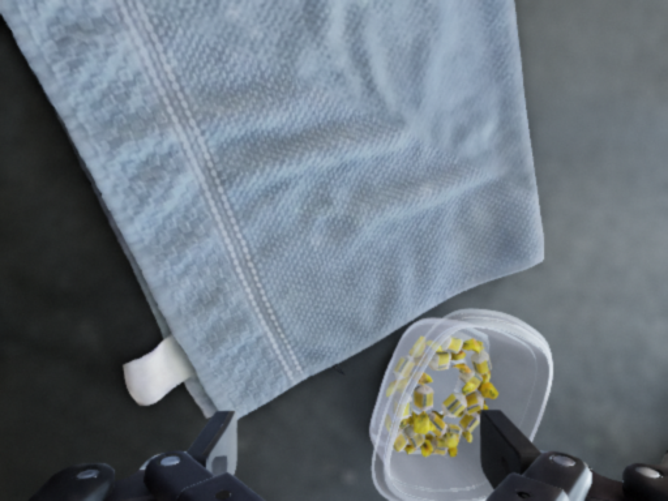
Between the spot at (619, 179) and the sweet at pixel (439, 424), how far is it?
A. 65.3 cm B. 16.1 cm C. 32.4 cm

C. 32.4 cm

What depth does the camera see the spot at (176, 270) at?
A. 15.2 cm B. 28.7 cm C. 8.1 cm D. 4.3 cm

B. 28.7 cm

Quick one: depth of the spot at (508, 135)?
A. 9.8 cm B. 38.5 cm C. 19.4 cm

B. 38.5 cm

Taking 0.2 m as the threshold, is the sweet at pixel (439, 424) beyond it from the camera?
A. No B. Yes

B. Yes

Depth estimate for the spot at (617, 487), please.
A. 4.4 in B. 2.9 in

A. 4.4 in

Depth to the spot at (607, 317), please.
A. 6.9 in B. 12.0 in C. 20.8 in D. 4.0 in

C. 20.8 in

